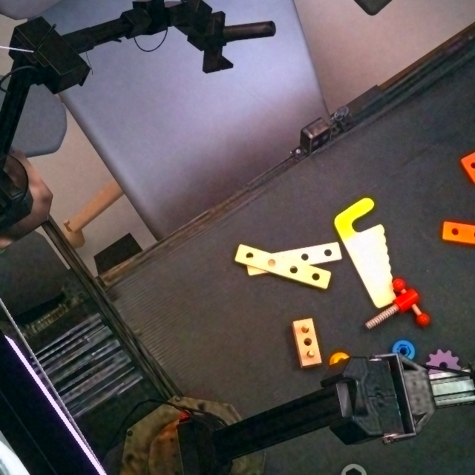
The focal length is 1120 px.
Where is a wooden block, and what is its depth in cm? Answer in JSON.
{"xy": [309, 361], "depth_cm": 169.7}
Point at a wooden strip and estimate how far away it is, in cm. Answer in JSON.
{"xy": [306, 272], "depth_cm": 175.3}
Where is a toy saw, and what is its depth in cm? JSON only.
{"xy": [379, 281], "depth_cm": 175.8}
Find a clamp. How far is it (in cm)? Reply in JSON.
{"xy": [407, 297], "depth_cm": 173.3}
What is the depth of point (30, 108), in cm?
201.4
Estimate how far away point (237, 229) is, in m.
1.781
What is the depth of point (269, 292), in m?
1.751
